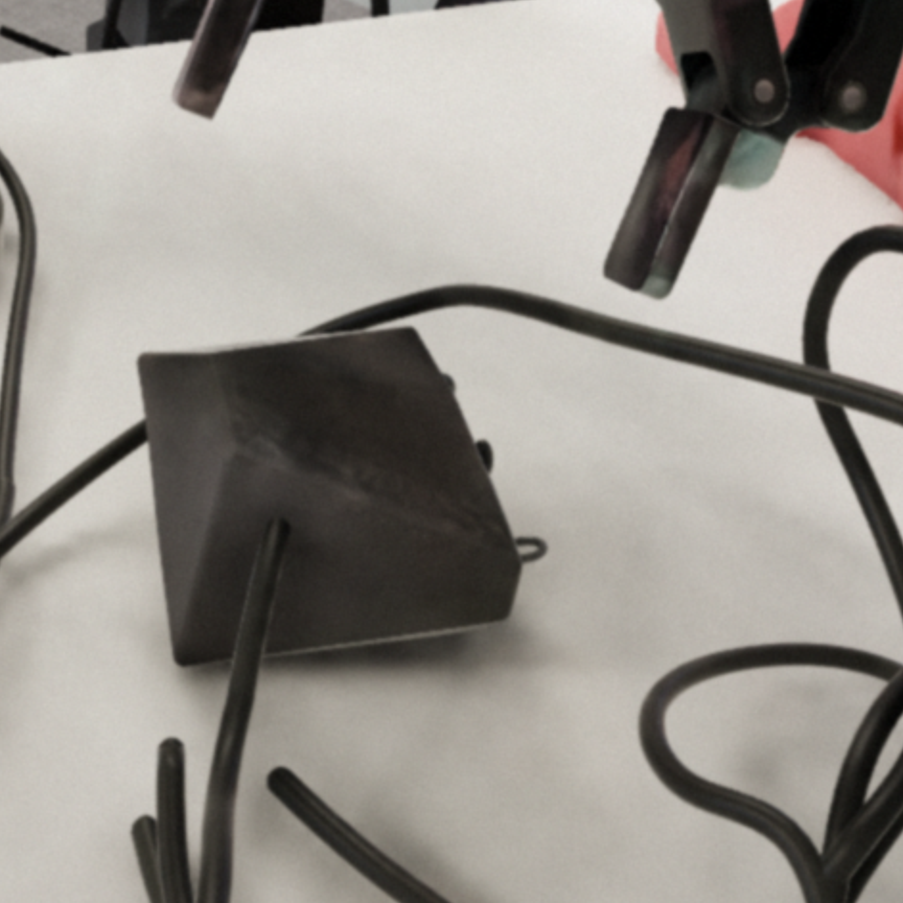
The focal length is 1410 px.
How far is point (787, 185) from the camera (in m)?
0.509
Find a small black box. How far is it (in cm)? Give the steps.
Pixel: (332, 426)
Edge pixels: (155, 510), (492, 469)
Size in pixels = sqrt((492 - 155)^2 + (510 - 469)^2) = 339 px
True size ≈ 5.7 cm
Depth = focal length * true size / size in pixels = 1410 * 5.7 / 339 = 23.7 cm
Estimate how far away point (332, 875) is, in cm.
20.4
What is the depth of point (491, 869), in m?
0.209
